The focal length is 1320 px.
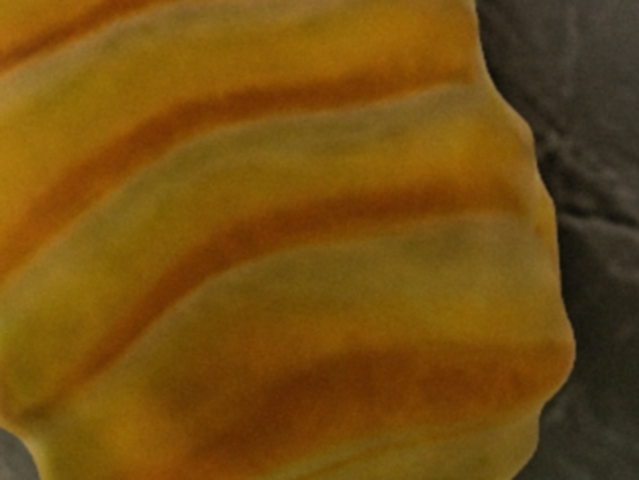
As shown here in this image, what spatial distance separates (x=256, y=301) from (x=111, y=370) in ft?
0.049

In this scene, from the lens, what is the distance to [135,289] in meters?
0.121

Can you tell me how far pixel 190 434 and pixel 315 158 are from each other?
2.8cm

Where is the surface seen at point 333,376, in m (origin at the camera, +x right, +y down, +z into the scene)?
(0.001, 0.013, 0.126)

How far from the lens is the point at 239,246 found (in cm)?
12.2

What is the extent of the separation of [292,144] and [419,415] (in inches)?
1.14

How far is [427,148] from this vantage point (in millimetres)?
126

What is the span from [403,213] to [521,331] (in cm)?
1.8

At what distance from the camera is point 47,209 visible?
11.9 cm

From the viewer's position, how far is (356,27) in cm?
12.3

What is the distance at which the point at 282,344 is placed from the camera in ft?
0.412

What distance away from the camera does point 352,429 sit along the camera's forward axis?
12.7 centimetres

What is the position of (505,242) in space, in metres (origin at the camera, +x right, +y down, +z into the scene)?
(0.019, 0.000, 0.133)

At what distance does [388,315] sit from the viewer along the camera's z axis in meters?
0.128

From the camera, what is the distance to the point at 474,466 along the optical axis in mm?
135

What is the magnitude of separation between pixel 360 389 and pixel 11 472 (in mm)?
53

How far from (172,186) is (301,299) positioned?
0.65 inches

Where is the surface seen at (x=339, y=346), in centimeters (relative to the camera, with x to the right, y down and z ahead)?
(0.2, 1.0, 12.6)
